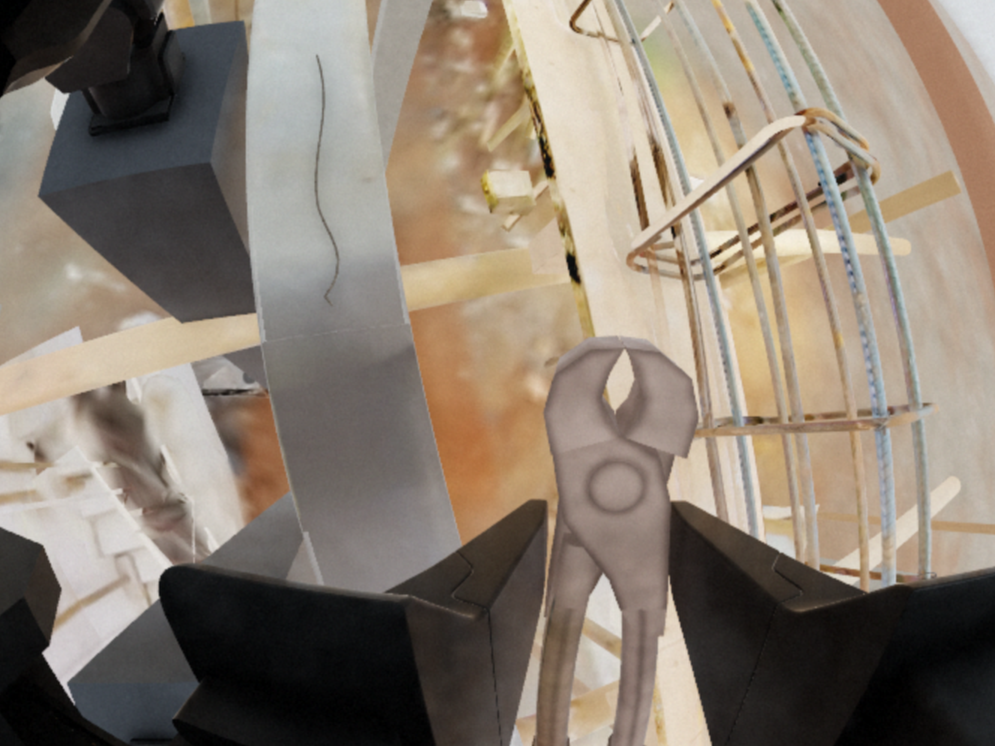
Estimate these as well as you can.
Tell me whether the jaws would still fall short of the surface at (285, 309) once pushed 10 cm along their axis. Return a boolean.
true

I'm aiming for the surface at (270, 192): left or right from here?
My answer: left.

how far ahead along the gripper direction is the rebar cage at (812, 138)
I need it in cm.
Approx. 23.1 cm.

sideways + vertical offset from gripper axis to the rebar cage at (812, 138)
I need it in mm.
It's 166 mm to the right and 166 mm up in the gripper's frame.

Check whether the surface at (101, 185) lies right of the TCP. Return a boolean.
false

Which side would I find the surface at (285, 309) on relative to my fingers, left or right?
Left!

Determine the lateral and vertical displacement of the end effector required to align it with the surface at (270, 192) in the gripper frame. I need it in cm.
To center the surface at (270, 192) on the tool axis, the gripper moves 19.0 cm to the left and 11.6 cm up.

